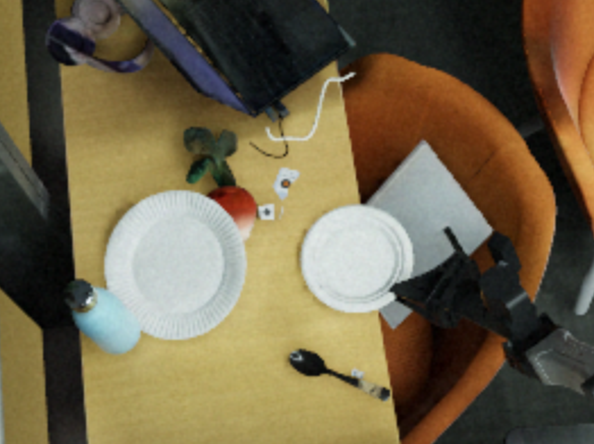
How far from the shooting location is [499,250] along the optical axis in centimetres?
170.5

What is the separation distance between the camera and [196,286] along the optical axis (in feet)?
5.884

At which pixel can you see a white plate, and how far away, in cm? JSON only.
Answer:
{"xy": [363, 261], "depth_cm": 181.7}

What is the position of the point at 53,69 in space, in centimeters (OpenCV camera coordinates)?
(-57.1, -35.8, 274.8)

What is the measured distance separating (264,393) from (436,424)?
0.926ft

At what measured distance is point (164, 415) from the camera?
1752 mm

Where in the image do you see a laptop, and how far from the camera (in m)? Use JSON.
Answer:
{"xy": [257, 37], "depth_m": 1.936}

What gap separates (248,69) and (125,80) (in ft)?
0.670

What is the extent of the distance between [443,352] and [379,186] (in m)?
0.308

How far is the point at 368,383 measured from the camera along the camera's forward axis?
1748 mm

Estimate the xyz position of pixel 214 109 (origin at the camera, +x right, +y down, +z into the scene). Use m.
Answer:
(-0.135, -0.183, 1.913)

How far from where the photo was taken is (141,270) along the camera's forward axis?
5.955 ft

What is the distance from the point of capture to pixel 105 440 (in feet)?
5.721

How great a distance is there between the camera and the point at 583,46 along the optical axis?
2.201 meters

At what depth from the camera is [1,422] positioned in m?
1.595
